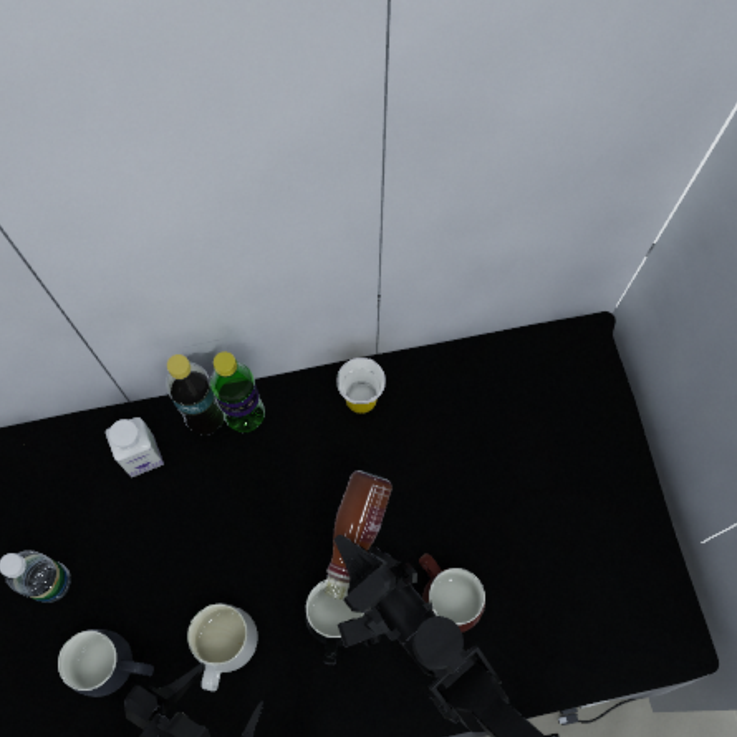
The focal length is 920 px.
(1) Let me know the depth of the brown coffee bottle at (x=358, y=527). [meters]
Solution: I'd say 1.18m.
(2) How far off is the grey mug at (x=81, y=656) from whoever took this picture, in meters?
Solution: About 1.35m.
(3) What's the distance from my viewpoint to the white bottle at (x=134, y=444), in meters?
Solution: The white bottle at (x=134, y=444) sits about 1.36m away.
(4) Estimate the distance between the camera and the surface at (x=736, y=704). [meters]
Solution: 1.42m or so.
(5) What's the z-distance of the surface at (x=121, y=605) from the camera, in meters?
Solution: The depth is 1.38m.
